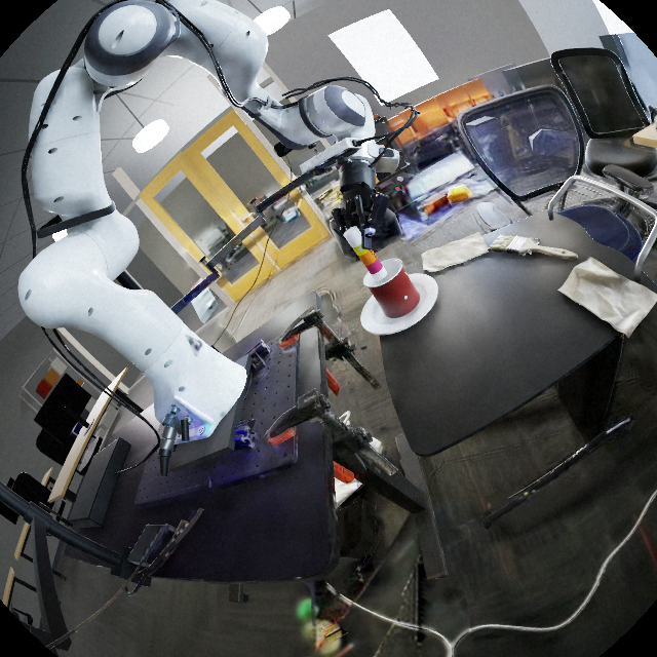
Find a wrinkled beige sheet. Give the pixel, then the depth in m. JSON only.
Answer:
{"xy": [591, 293], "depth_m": 0.336}

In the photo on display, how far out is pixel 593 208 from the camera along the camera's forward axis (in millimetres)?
679

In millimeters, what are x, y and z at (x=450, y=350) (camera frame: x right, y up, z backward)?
(208, -38, -472)

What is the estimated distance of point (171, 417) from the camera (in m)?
0.438

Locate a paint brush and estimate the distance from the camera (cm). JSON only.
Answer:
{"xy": [513, 241], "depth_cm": 53.1}

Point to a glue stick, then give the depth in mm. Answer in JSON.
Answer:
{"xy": [376, 272], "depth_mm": 566}

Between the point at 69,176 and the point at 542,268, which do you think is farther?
the point at 542,268

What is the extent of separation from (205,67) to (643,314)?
73.6cm

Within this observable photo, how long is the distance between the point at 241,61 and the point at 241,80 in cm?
4.7

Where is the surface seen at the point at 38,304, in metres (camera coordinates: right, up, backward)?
(-0.359, 0.030, -0.236)

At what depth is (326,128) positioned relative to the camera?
468 mm

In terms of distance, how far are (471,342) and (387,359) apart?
165mm

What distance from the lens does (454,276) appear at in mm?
601

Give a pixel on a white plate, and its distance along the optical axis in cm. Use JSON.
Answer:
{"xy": [428, 292], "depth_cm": 59.9}

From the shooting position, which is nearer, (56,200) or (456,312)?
(56,200)

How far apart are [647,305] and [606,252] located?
165 mm

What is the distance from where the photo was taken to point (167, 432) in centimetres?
42.6

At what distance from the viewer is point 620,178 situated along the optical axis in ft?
1.692

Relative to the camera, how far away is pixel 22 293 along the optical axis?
0.734ft

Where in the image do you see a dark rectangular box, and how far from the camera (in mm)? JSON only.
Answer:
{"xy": [88, 498], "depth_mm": 562}

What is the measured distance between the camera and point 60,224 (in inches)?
10.32

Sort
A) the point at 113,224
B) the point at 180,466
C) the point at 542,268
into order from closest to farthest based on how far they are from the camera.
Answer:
the point at 113,224 → the point at 180,466 → the point at 542,268

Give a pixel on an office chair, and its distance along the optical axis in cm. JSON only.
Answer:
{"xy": [515, 144], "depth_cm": 86.7}
